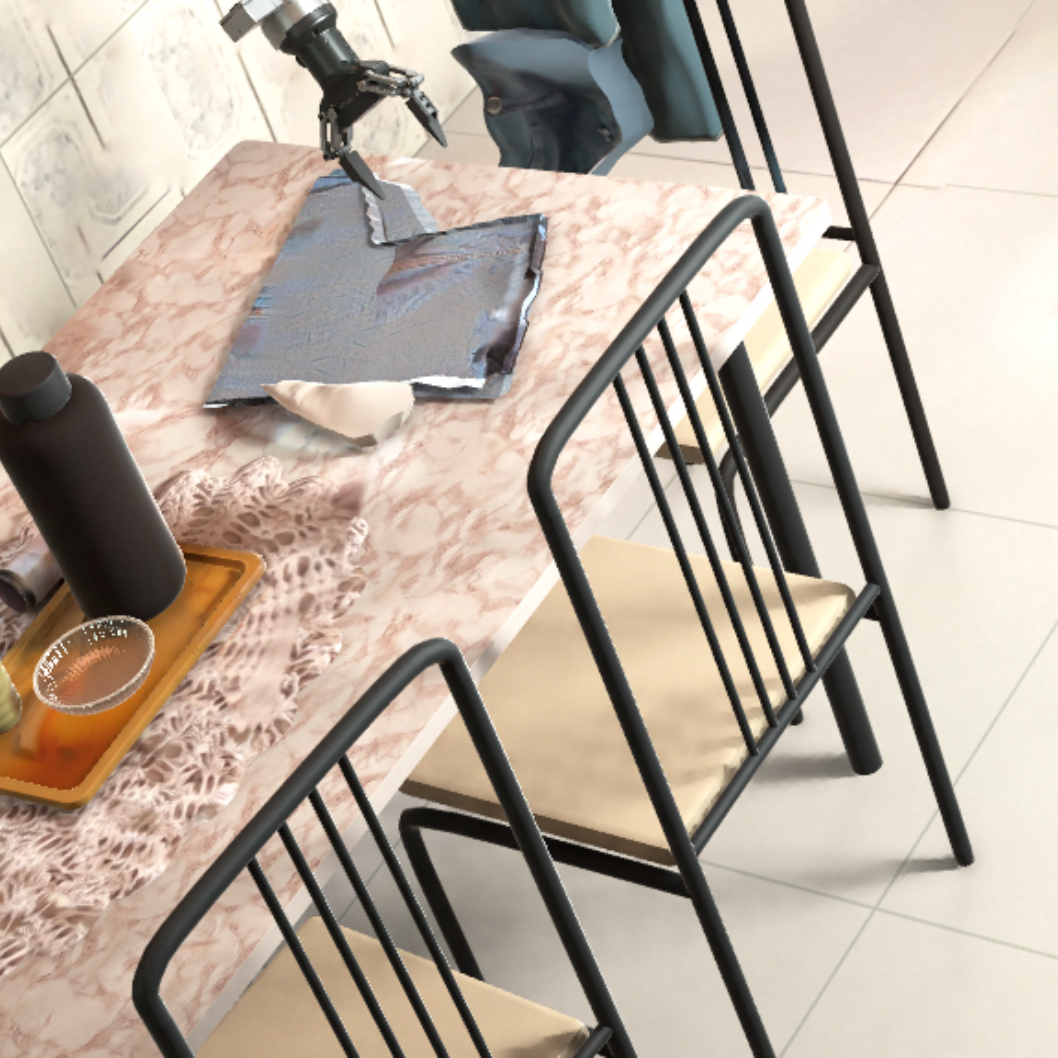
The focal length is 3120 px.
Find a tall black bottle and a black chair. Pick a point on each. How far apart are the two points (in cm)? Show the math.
Tall black bottle: at (135, 559), depth ~ 297.7 cm
Black chair: at (393, 987), depth ~ 303.3 cm
Offset across the image ~ 48.4 cm
Depth offset = 303.3 - 297.7 = 5.6 cm
Total distance = sqrt(offset across the image**2 + depth offset**2) = sqrt(48.4**2 + 5.6**2) = 48.7 cm
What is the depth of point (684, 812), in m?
3.080
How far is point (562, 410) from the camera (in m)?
2.750
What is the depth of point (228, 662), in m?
2.951
